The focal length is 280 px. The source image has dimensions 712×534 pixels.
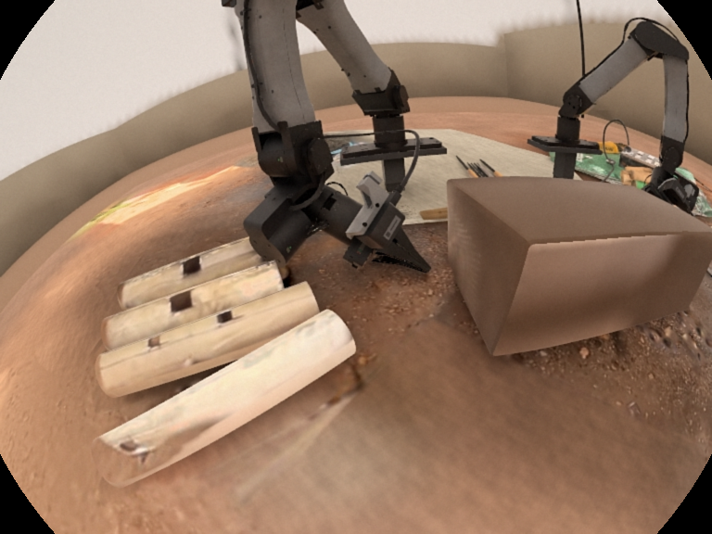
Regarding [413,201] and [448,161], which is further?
[448,161]

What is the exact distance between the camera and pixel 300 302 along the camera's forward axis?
0.259 metres

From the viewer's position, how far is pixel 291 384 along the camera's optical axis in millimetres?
197

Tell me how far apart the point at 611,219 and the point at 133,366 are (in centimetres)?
48.0

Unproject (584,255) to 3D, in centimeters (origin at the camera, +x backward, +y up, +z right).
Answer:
(-16.4, 0.9, 17.7)

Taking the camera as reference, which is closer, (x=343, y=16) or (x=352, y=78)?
(x=343, y=16)

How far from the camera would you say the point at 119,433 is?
13.2 centimetres

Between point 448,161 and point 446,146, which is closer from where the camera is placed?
point 448,161

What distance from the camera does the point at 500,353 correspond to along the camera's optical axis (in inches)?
8.93

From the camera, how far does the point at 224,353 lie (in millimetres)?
235

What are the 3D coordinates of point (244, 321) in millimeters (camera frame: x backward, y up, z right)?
(-242, -51, -105)

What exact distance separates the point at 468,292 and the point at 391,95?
1.168ft

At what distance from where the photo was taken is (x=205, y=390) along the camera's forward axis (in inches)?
6.78

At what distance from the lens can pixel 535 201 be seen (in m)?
0.233

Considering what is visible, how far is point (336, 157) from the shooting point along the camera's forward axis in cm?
72.6

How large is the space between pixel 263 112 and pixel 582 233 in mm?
318

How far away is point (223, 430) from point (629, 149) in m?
1.252
